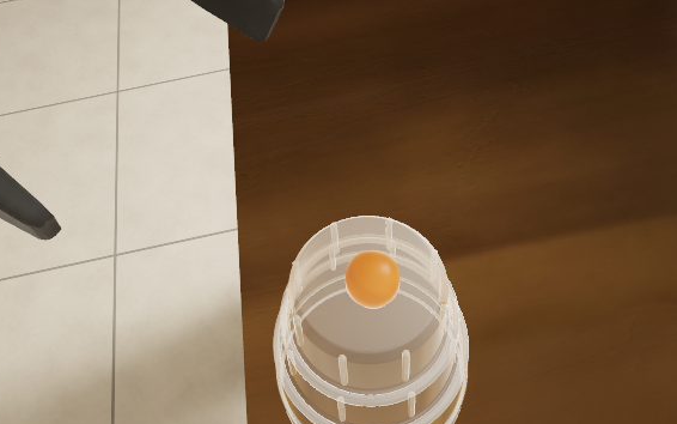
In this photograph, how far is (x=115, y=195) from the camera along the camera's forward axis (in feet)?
3.621

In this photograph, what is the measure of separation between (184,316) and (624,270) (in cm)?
88.7

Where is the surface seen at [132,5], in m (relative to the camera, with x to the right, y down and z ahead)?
(-0.562, -0.562, 1.432)

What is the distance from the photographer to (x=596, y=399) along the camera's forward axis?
145 mm

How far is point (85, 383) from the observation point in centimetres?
90.2

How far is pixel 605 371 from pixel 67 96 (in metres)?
1.371

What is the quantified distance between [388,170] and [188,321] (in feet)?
2.755

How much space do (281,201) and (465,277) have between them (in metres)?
0.066

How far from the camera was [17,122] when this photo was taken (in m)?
1.231

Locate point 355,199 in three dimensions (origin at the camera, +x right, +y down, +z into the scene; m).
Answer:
(0.006, -0.004, 0.183)

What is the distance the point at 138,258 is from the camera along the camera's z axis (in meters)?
1.023

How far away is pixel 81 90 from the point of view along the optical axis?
1.273 metres

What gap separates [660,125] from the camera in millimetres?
191

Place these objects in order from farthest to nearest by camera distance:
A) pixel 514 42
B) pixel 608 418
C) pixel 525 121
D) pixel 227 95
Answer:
1. pixel 227 95
2. pixel 514 42
3. pixel 525 121
4. pixel 608 418

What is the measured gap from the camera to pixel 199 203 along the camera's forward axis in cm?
108.1

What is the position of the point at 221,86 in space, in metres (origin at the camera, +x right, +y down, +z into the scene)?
(-0.276, -0.296, 1.249)

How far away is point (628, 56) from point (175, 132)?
1.093 m

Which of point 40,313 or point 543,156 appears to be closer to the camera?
point 543,156

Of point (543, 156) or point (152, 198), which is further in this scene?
point (152, 198)

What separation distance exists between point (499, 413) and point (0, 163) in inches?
51.53

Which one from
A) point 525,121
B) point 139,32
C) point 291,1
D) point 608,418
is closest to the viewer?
point 608,418

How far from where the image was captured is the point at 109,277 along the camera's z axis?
3.297ft

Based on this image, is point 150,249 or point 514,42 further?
point 150,249
